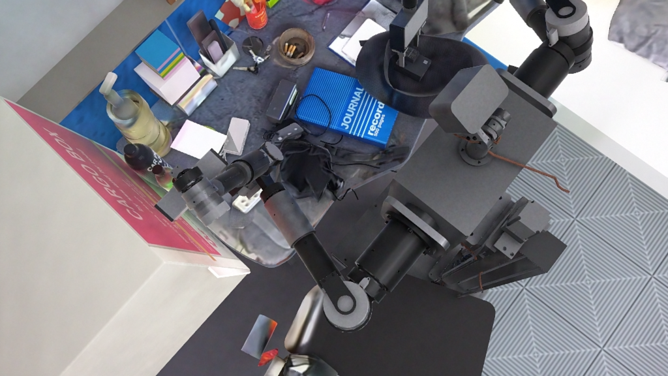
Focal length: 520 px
the white power bank seen at (237,134) observed depth (m) ... 1.55
the spot at pixel (15,215) camera depth (m) ... 0.99
depth of the black bag seen at (316,172) (m) ... 1.49
depth to the blue notebook seen at (352,117) (m) ... 1.55
the pump bottle seen at (121,110) distance from viewpoint (m) ... 1.32
